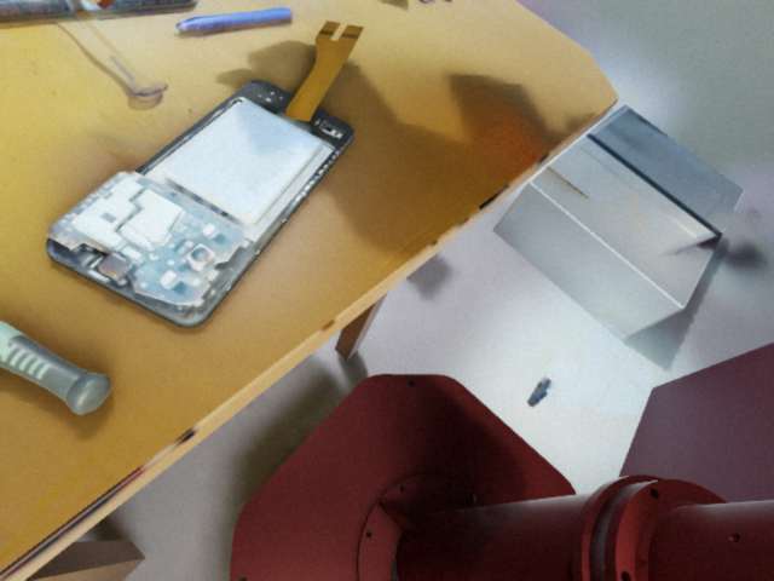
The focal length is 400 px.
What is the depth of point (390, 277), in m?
0.215
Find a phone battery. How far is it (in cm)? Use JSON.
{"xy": [249, 165], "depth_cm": 21.5}
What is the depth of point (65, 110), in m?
0.214
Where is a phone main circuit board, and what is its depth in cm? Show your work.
Location: (161, 220)
Edges: (83, 199), (210, 272)
Size in the image = √((210 - 83)² + (272 - 199)²) = 146 px
True size ≈ 6.6 cm
Depth = focal length × true size / size in the image = 400 × 6.6 / 146 = 18.1 cm
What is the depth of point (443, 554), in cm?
47.8
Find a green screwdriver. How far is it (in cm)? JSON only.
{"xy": [80, 391], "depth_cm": 13.9}
